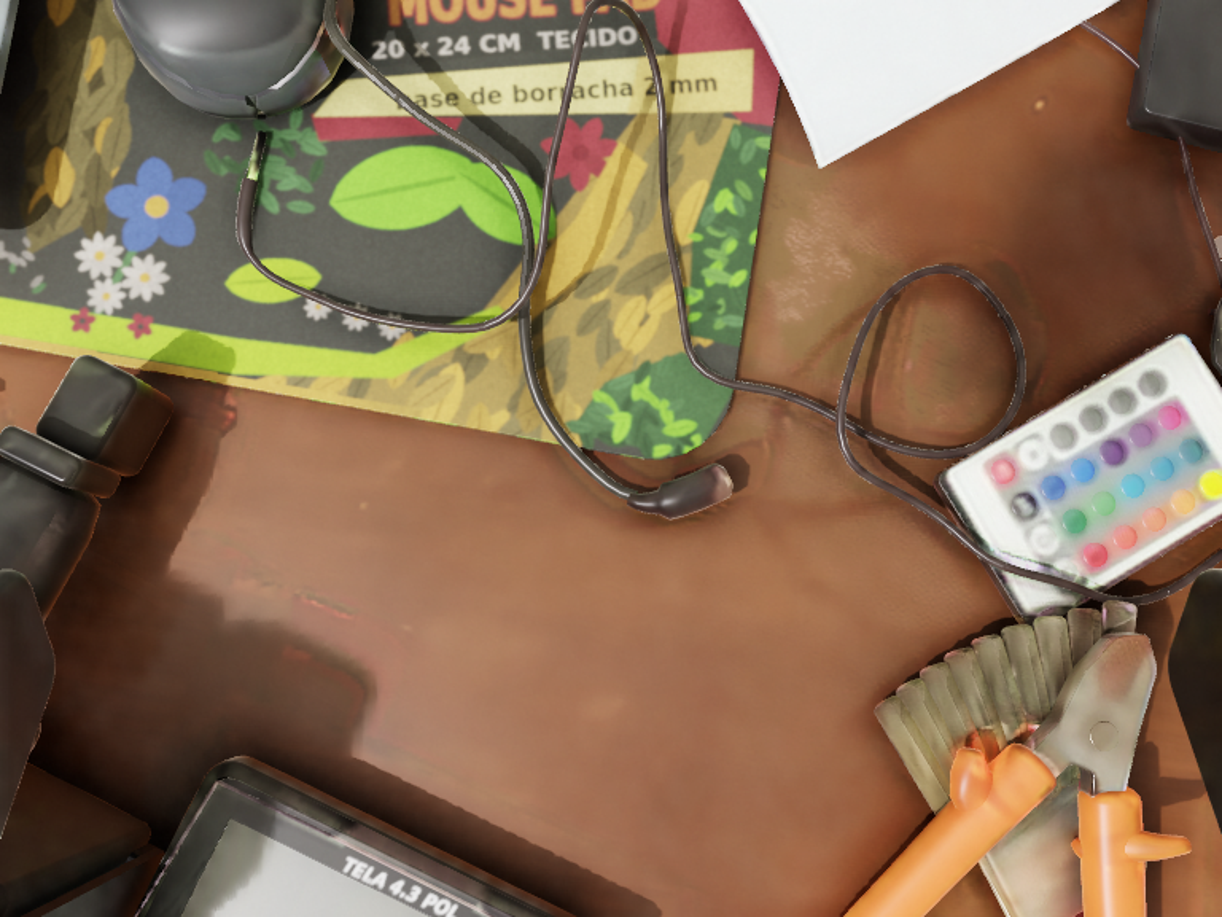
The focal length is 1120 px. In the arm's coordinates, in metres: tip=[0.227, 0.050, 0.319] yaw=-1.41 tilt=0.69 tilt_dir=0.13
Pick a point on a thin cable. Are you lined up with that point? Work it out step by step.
Thin cable: at (247, 245)
Where the gripper would land, going straight down: (589, 617)
Offset right in the image: about -0.101 m
Offset up in the image: about 0.108 m
Image right, in the arm's axes = (cos(yaw), sin(yaw)) = (cos(-1.41), sin(-1.41)) = (0.160, -0.987)
Image up, in the arm's axes = (-sin(yaw), cos(yaw)) = (0.987, 0.160)
Move = offset right * image right + offset up * image up = -0.101 * (0.160, -0.987) + 0.108 * (0.987, 0.160) = (0.090, 0.117) m
Target = tip + move = (0.227, 0.050) + (0.090, 0.117) = (0.317, 0.167) m
Distance to move = sqrt(0.090^2 + 0.117^2) = 0.148 m
Lined up (within 0.02 m)? 0.148 >= 0.02, so no
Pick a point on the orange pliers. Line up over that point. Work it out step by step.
Orange pliers: at (1113, 669)
Where the gripper would land, going straight down: (589, 617)
Offset right in the image: about 0.139 m
Offset up in the image: about -0.013 m
Image right, in the arm's axes = (cos(yaw), sin(yaw)) = (cos(-1.41), sin(-1.41)) = (0.160, -0.987)
Image up, in the arm's axes = (-sin(yaw), cos(yaw)) = (0.987, 0.160)
Move = offset right * image right + offset up * image up = 0.139 * (0.160, -0.987) + (-0.013) * (0.987, 0.160) = (0.009, -0.139) m
Target = tip + move = (0.227, 0.050) + (0.009, -0.139) = (0.236, -0.089) m
Distance to move = sqrt(0.009^2 + (-0.139)^2) = 0.139 m
Lined up before moving (within 0.02 m)? 0.139 >= 0.02, so no
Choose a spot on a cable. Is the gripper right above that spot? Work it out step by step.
Cable: at (672, 495)
Where the gripper would land, going straight down: (589, 617)
Offset right in the image: about 0.023 m
Offset up in the image: about 0.034 m
Image right, in the arm's axes = (cos(yaw), sin(yaw)) = (cos(-1.41), sin(-1.41)) = (0.160, -0.987)
Image up, in the arm's axes = (-sin(yaw), cos(yaw)) = (0.987, 0.160)
Move = offset right * image right + offset up * image up = 0.023 * (0.160, -0.987) + 0.034 * (0.987, 0.160) = (0.037, -0.017) m
Target = tip + move = (0.227, 0.050) + (0.037, -0.017) = (0.264, 0.033) m
Distance to move = sqrt(0.037^2 + (-0.017)^2) = 0.041 m
Lined up (within 0.02 m)? 0.041 >= 0.02, so no
